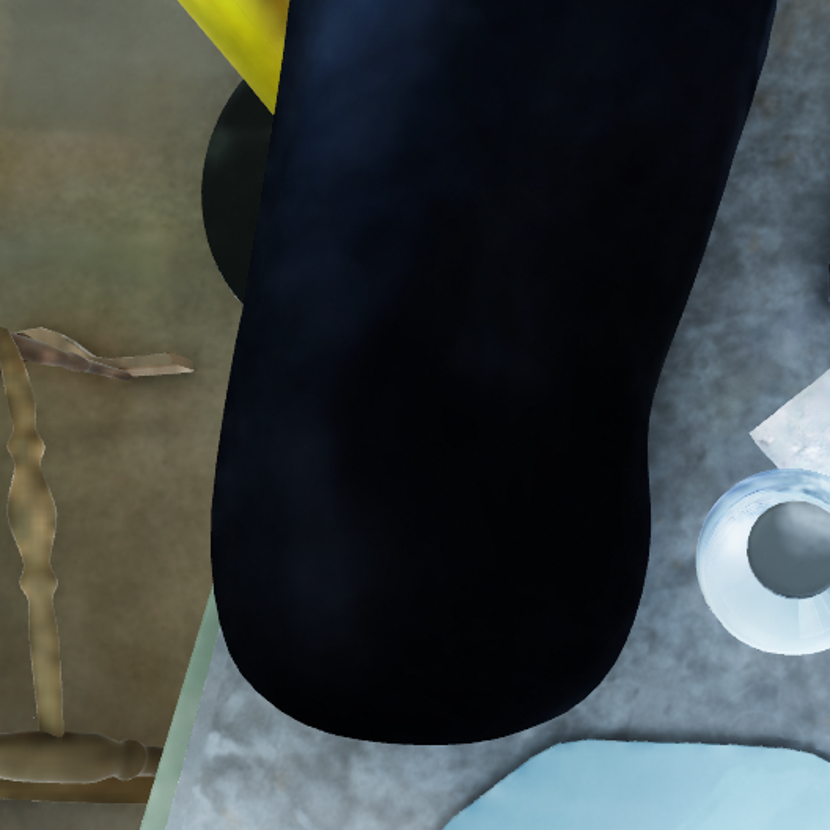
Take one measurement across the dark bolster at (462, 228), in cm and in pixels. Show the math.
True span ≈ 16.9 cm
Endpoints: (262, 187), (696, 277)
Apparent span = √((696 − 262)² + (277 − 187)²) = 443 px
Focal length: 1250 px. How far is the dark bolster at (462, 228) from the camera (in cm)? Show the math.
Depth = focal length × true span / apparent span = 1250 × 16.9 / 443 = 47.7 cm
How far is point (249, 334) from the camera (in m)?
0.46
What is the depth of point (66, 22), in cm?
130.1
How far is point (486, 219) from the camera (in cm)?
44.2
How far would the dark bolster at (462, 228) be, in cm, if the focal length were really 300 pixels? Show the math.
Depth = focal length × true span / apparent span = 300 × 16.9 / 443 = 11.4 cm
